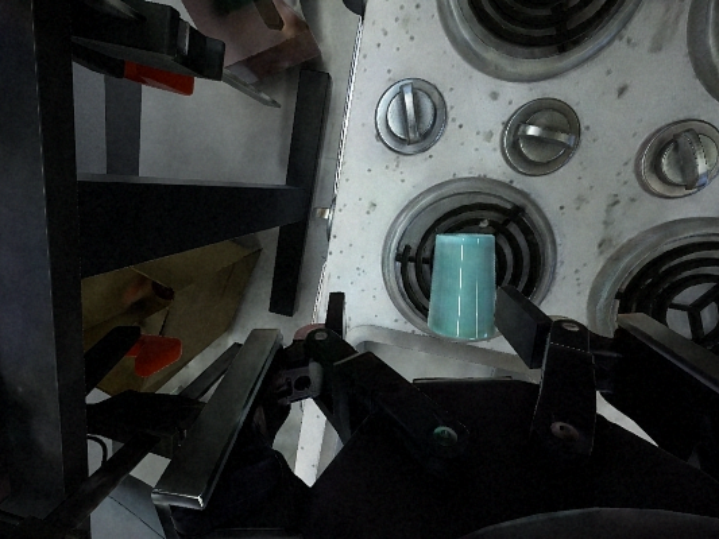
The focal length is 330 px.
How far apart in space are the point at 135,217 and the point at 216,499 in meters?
0.30

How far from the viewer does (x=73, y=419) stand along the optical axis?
183 millimetres

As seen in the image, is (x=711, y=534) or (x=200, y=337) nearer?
(x=711, y=534)

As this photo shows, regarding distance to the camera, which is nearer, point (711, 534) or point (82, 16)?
point (711, 534)

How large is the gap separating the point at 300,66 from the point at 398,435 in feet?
2.87

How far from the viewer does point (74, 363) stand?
0.18m

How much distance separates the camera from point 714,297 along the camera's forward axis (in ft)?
0.78

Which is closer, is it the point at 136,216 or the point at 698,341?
the point at 698,341

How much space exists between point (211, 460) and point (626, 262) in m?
0.29

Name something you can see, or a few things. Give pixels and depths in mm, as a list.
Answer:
- stove knob (542,125): 227 mm
- light teal cup (463,313): 210 mm

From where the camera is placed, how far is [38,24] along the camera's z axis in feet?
0.42

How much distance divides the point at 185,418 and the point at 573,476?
0.879 feet

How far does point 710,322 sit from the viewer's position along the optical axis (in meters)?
0.25

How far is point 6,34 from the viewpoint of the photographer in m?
0.13

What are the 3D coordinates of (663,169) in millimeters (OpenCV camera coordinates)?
(208, -69, 225)

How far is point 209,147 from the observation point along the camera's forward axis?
834 millimetres

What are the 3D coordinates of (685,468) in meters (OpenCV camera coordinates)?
(0.065, 0.040, 0.066)

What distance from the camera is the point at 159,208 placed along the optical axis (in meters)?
0.32
